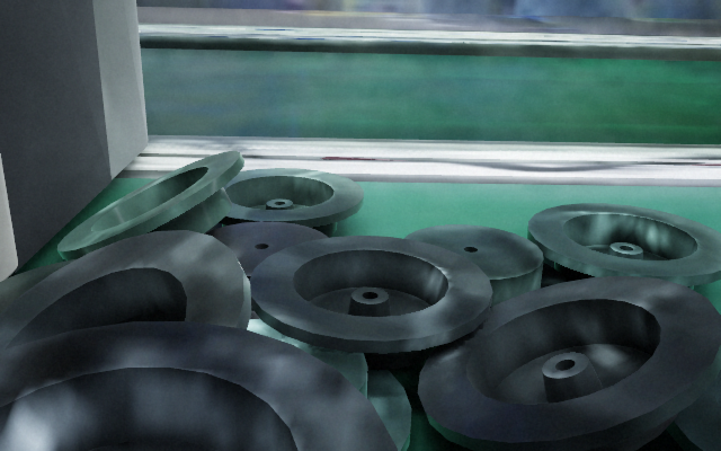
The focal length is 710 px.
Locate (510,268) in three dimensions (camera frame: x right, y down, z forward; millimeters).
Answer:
(28, 8, 134)

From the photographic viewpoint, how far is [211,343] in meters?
0.066

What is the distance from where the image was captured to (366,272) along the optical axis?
0.136 m

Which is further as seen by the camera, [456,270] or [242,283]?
[456,270]

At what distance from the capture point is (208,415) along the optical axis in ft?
0.207

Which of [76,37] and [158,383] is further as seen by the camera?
[76,37]

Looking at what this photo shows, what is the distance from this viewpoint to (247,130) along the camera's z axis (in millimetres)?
294

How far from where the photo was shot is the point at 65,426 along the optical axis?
0.061 metres

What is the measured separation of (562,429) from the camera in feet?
0.268

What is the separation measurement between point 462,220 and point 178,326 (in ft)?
0.416

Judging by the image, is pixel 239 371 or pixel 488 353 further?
pixel 488 353

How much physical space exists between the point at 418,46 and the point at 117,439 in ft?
1.647

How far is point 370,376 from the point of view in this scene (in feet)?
0.365

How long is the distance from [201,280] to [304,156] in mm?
152

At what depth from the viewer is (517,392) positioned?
0.106 metres

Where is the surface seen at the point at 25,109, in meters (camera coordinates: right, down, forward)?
(-0.068, -0.023, 0.143)

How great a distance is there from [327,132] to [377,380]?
0.195m
